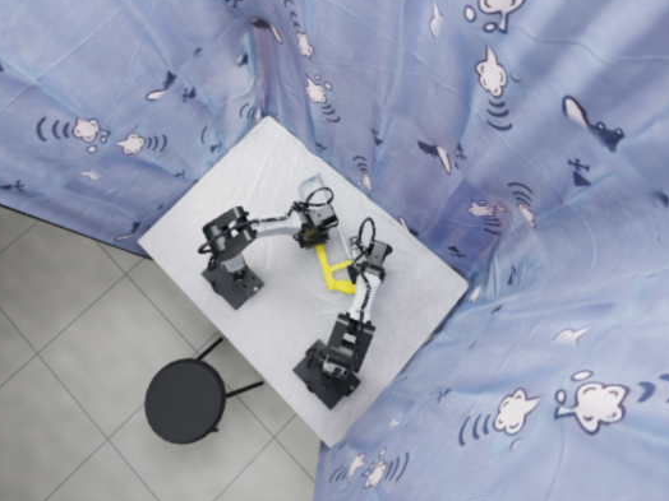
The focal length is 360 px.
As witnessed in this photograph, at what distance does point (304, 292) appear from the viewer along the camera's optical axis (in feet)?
4.20

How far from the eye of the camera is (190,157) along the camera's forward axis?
124.5 centimetres

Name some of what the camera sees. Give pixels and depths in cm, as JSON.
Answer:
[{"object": "stool", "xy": [180, 407], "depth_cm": 145.8}]

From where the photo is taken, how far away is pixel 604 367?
0.43 metres

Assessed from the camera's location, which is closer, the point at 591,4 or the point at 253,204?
the point at 591,4

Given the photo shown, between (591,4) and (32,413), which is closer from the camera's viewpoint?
(591,4)

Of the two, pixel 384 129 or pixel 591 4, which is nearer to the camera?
pixel 591 4

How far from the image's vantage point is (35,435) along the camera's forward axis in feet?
6.13

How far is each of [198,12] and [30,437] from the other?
219.2 centimetres

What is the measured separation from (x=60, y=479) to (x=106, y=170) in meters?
1.75

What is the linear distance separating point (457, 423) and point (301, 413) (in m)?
0.71

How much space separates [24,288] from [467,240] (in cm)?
231.8

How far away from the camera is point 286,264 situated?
51.12 inches

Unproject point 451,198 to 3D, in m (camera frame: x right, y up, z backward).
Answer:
(0.314, 0.142, -0.975)

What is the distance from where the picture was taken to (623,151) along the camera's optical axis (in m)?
0.50

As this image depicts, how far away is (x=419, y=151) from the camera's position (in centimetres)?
98.1

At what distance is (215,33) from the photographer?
3.236ft

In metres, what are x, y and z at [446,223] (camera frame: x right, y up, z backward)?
(0.337, 0.082, -1.096)
